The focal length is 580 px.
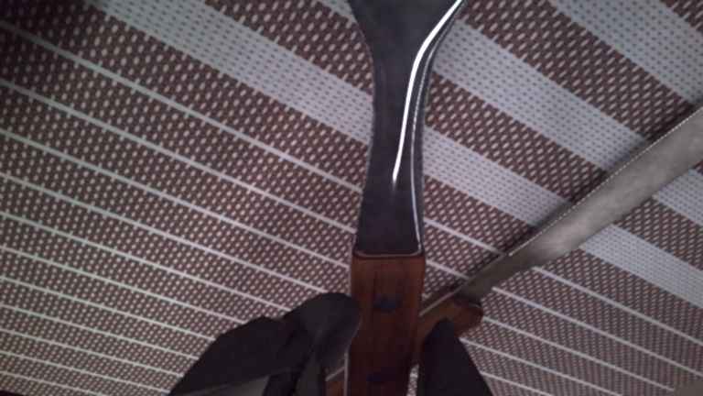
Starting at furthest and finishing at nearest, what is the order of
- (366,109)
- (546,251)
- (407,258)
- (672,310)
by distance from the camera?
(672,310), (546,251), (366,109), (407,258)

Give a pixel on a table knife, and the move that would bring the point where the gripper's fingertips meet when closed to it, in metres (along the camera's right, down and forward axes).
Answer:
[455,305], offset (0.022, -0.001, 0.039)

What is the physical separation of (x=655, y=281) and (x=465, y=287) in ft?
0.193

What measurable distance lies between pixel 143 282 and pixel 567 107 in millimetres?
117

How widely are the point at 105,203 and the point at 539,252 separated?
10.8 cm

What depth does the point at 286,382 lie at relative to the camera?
0.078 meters

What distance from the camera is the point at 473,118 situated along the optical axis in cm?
12.4

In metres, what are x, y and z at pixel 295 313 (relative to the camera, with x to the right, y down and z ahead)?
(-0.008, 0.017, 0.087)

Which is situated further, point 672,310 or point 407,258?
point 672,310

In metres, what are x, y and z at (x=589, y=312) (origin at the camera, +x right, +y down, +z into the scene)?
(0.073, 0.035, 0.178)

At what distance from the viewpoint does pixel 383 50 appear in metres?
0.072

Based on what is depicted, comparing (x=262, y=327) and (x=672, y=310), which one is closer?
(x=262, y=327)

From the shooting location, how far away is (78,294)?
0.528 ft

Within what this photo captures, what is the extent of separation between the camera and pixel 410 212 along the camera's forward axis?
90mm

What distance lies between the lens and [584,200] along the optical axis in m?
0.136

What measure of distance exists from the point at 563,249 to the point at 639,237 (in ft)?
0.075

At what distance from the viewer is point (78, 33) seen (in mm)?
106

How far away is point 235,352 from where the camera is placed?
77 mm
